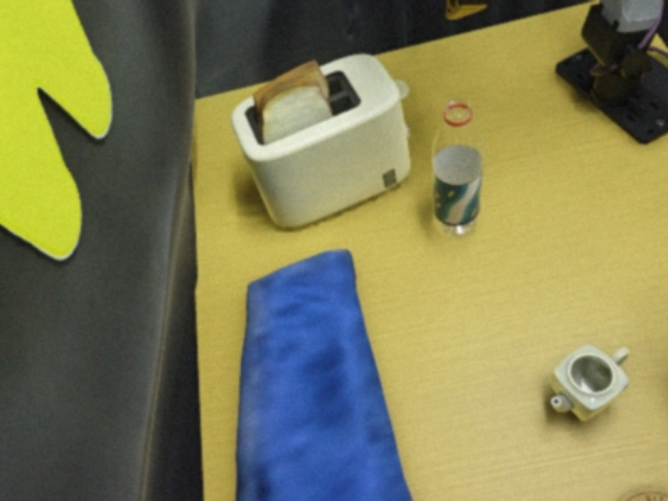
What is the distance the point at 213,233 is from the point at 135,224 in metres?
0.321

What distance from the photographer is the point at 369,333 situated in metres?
0.843

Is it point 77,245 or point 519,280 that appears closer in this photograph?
point 77,245

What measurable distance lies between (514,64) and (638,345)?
0.511m

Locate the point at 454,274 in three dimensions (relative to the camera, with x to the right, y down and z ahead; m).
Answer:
(0.160, 0.032, 0.868)

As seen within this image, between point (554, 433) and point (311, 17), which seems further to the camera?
point (311, 17)

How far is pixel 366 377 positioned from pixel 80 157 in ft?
1.339

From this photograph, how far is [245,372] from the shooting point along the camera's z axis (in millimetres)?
816

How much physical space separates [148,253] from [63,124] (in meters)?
0.164

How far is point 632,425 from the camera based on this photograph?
0.722m

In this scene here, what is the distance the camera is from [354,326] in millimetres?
822

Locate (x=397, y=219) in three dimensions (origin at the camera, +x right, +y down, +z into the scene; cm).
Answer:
(9.1, -4.5, 93.5)

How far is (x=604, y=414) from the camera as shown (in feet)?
2.409

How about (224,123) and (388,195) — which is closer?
(388,195)

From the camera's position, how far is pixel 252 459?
0.759 metres

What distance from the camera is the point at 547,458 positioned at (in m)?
0.719

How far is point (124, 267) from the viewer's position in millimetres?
630
